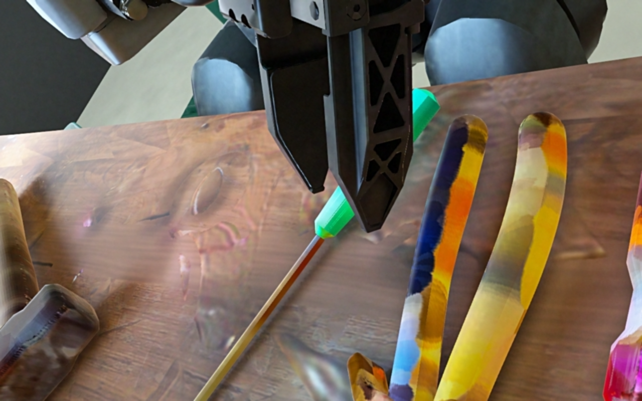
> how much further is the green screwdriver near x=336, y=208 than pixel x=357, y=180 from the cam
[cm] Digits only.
8.1
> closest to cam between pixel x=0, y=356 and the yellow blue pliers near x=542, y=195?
yellow blue pliers near x=542, y=195
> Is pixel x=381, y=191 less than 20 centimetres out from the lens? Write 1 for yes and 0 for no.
0
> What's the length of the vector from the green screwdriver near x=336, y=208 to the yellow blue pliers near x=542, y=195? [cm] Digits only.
10.1
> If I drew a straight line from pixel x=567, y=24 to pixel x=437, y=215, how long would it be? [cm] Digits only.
21.5
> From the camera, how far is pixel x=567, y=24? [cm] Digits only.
42.5
